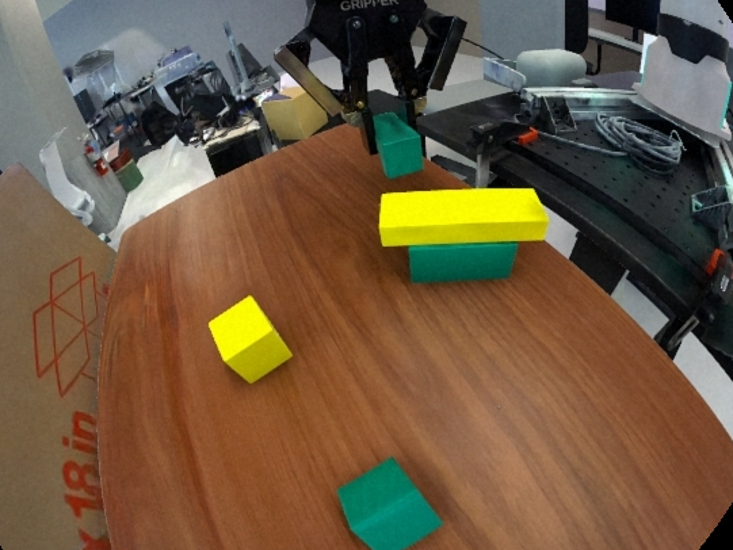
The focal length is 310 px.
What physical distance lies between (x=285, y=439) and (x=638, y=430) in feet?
0.58

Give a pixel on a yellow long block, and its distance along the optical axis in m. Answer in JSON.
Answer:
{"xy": [512, 213], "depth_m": 0.145}

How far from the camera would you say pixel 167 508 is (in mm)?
108

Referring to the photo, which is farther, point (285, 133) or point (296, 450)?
point (285, 133)

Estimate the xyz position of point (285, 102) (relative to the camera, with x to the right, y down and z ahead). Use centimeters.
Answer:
(-30.9, -66.7, 104.3)

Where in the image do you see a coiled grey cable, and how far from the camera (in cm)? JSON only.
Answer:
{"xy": [641, 151], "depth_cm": 24.0}

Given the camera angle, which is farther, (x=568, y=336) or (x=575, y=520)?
(x=568, y=336)

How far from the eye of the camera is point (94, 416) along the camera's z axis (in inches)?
6.12

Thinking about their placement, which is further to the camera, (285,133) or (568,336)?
(285,133)

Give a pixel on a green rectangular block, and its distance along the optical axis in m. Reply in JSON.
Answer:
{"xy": [461, 263], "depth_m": 0.166}

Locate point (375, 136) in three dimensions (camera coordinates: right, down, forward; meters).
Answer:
(0.008, -0.101, 0.212)

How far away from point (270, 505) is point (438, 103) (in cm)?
127.3

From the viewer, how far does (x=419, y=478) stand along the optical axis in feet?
0.37

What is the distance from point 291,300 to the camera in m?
0.19

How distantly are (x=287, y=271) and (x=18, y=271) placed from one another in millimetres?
241

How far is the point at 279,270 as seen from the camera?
0.687ft

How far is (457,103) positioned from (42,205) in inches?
49.37

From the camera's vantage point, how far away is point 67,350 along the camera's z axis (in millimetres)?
162

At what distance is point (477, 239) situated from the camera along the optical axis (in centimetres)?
15.4

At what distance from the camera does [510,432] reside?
0.12 metres
